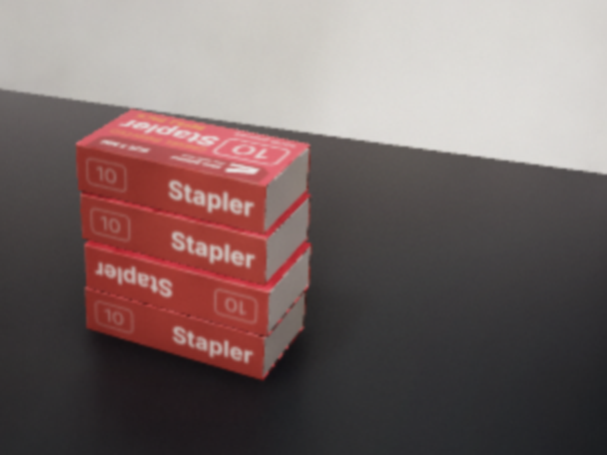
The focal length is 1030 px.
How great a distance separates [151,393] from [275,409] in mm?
30

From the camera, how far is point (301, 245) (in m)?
0.261

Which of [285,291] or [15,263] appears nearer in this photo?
[285,291]

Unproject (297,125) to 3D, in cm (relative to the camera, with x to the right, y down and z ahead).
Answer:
(-0.2, -4.1, 41.5)

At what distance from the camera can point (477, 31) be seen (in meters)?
0.381

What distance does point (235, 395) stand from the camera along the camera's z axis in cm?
24.8

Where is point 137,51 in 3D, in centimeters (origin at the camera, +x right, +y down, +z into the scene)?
(-6.8, -7.2, 41.9)

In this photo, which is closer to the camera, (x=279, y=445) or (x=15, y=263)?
(x=279, y=445)

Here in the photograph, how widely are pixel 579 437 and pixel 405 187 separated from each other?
13.7 cm

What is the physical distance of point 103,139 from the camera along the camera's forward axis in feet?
0.820

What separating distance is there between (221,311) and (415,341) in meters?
0.056

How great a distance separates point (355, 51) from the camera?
1.299ft

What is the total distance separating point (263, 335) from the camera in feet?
0.809

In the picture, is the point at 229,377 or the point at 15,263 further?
the point at 15,263

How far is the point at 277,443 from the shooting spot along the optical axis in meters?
0.233

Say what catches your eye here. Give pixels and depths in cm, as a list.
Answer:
- red staple box (191,157): 24.3 cm

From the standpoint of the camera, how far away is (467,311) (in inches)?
11.38

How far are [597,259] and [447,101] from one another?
100 mm
